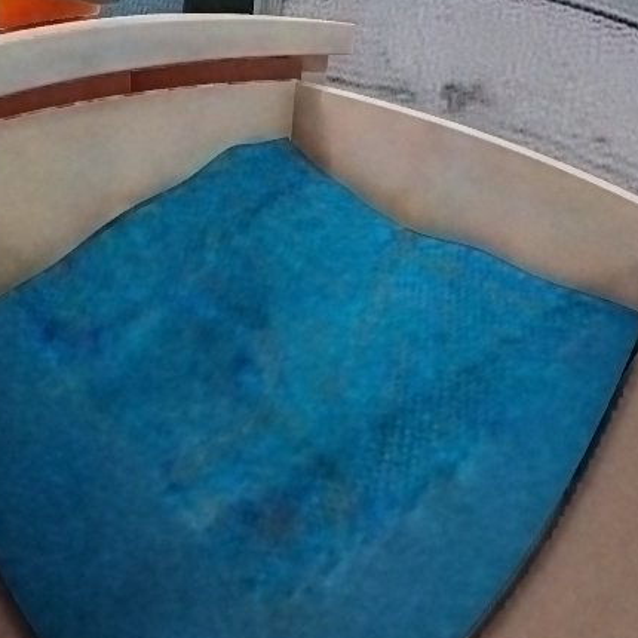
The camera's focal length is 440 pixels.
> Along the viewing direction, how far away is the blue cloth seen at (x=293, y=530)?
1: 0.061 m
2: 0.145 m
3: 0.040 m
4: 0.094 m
1
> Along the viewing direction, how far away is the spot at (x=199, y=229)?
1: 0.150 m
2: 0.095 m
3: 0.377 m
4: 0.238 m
2
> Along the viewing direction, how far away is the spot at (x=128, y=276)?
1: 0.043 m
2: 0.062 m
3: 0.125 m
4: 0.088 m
4
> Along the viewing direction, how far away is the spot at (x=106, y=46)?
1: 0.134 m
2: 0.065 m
2
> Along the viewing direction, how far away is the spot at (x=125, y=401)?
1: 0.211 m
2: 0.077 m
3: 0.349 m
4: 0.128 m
2
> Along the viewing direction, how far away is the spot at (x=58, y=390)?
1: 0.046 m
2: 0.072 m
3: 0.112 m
2
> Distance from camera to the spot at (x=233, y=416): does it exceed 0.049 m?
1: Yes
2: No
1
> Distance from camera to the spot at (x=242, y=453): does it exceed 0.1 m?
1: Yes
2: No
2
